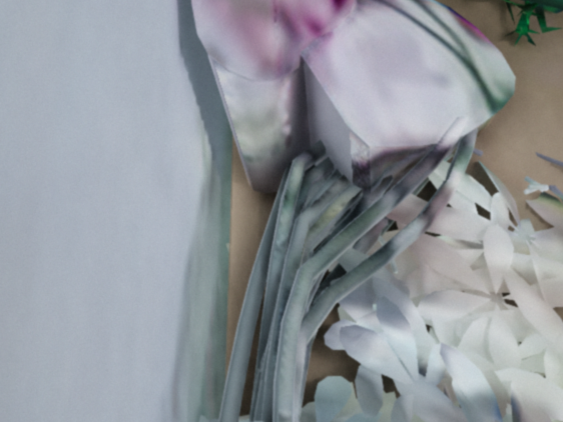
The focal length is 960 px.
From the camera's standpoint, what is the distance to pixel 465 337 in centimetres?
19.6

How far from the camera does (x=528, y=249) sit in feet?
0.70

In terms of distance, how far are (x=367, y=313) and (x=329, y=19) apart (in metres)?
0.07

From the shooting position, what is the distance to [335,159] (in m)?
0.21

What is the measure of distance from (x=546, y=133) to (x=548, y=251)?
0.04 metres

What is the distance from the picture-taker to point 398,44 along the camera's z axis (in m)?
0.22

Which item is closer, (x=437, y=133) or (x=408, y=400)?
(x=408, y=400)

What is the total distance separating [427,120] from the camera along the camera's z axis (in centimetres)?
21.6

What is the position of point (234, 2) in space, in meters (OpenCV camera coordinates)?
(-0.010, -0.043, 0.197)

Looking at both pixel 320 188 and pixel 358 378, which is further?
pixel 320 188

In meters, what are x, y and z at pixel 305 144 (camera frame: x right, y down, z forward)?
(0.006, -0.016, 0.228)

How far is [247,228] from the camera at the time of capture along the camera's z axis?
22.7cm

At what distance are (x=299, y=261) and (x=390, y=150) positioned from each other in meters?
0.03

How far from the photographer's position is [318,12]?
0.697 feet

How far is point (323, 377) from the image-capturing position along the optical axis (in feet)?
0.66

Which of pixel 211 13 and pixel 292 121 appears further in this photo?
pixel 292 121

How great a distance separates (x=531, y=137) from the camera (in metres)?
0.23

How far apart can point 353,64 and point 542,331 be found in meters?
0.07

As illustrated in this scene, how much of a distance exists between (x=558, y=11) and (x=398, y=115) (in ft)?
0.26

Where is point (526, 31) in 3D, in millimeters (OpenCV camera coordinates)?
(64, -47, 248)

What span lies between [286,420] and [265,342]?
27mm
